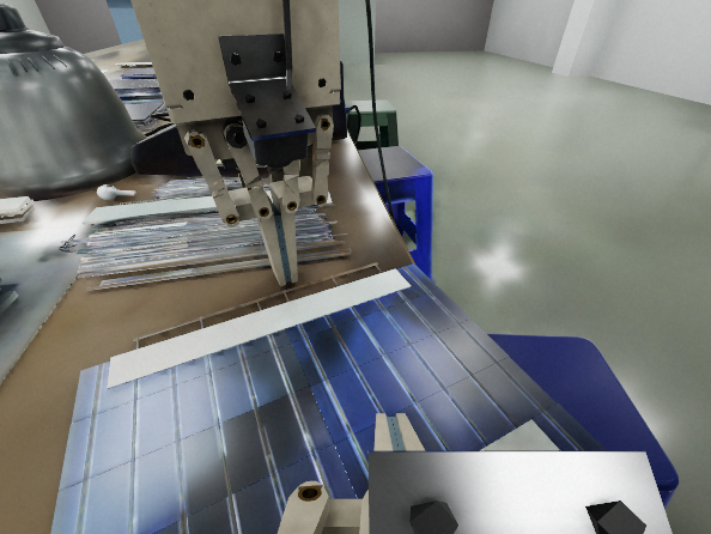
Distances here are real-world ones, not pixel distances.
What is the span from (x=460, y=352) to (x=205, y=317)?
0.159m

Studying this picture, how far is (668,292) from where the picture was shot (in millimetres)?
1328

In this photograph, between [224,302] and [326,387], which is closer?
[326,387]

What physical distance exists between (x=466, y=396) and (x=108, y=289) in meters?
0.248

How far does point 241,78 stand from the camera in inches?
5.74

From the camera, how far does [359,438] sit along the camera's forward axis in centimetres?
15.4

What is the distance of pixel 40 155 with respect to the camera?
334mm

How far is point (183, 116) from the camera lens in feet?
0.479

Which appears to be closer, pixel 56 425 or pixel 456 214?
pixel 56 425

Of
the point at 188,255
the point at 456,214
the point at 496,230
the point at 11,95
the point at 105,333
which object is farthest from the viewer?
the point at 456,214

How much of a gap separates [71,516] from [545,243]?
5.936 ft

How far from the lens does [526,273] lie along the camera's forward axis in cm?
142.7

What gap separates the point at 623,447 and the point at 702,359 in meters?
1.021

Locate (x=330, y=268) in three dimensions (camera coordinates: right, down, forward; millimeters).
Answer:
(-19, 1, 255)

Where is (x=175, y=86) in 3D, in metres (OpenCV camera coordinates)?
(-0.075, -0.075, 0.139)

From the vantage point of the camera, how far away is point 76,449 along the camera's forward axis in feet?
0.494

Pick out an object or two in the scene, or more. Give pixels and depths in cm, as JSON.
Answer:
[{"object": "white strip", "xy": [213, 337], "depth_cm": 19.9}]

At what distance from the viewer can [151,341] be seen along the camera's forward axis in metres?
0.201
